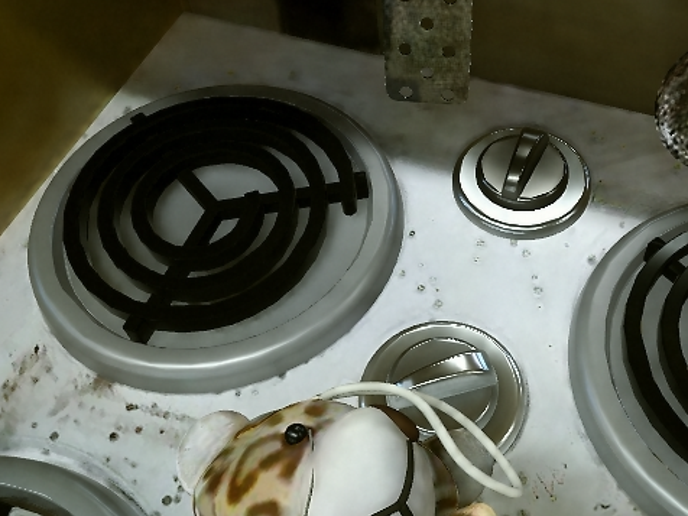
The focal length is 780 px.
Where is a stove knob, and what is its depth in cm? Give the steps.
Location: (525, 181)
Edges: (482, 192), (562, 153)
Size in pixels = √((562 - 482)² + (192 - 153)²) = 89 px
Physical size ≈ 3.5 cm
Distance = focal length · physical size / size in pixels = 780 · 3.5 / 89 = 30.7 cm
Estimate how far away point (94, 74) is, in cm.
31.9
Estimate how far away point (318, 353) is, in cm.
26.3
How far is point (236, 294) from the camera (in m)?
0.271
